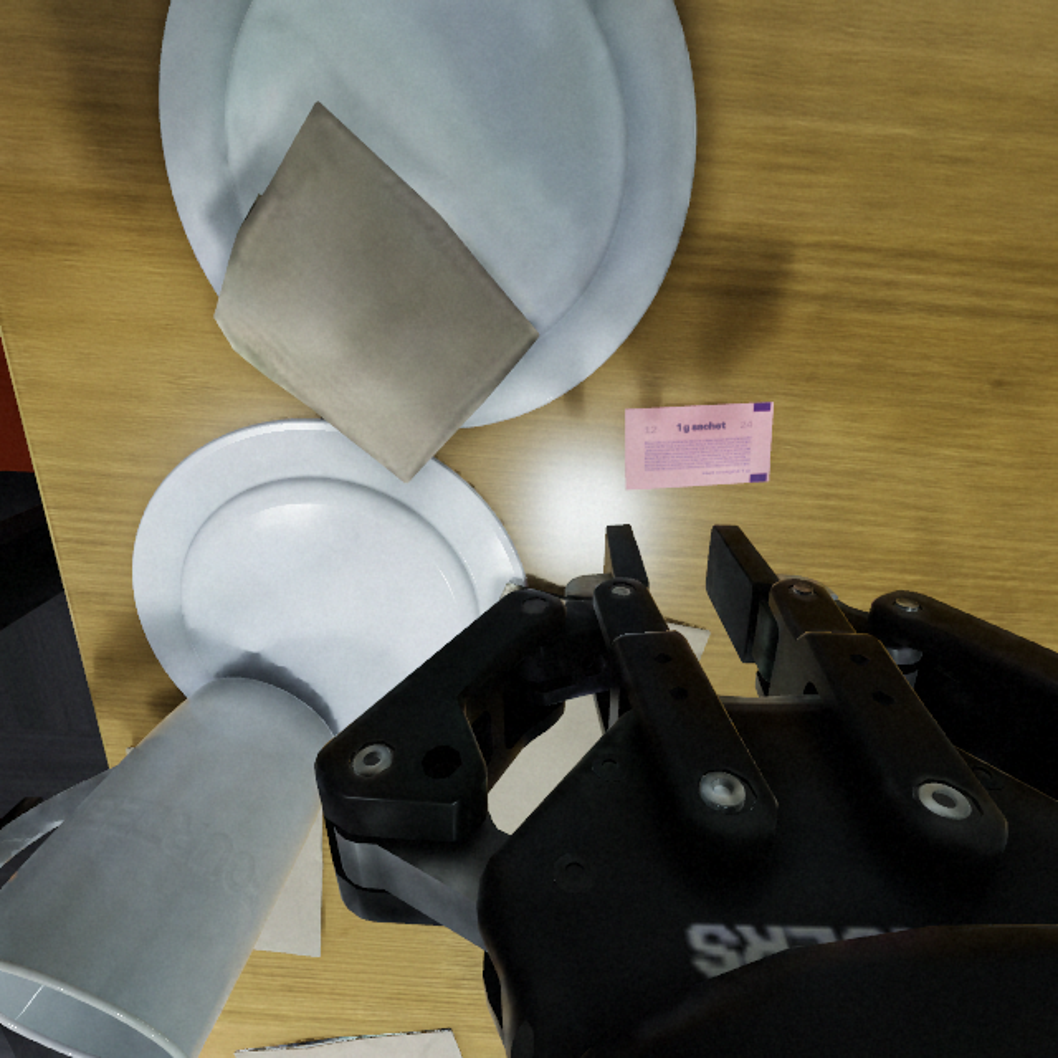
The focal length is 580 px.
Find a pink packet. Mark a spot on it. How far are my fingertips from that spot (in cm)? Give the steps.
Where the fingertips would meet: pixel (669, 554), depth ≈ 16.8 cm
Pink packet: pixel (653, 455), depth ≈ 24.5 cm
Forward = object depth − fingertip depth = 24.5 − 16.8 = 7.7 cm
Right of the fingertips ≈ 1.2 cm
Down from the fingertips ≈ -3.8 cm
Total distance = √(forward² + right² + down²) = √(7.7² + 1.2² + (-3.8)²) = 8.7 cm
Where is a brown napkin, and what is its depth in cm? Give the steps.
Position in the image: (306, 316)
Edge pixels: (277, 383), (437, 211)
Size in the image = √((437 − 277)² + (383 − 211)²) = 235 px
True size ≈ 9.1 cm
Distance from the camera = focal length × true size / size in the image = 580 × 9.1 / 235 = 22.5 cm
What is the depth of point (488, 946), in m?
0.06
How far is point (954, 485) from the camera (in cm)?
24.9
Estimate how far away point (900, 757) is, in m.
0.07
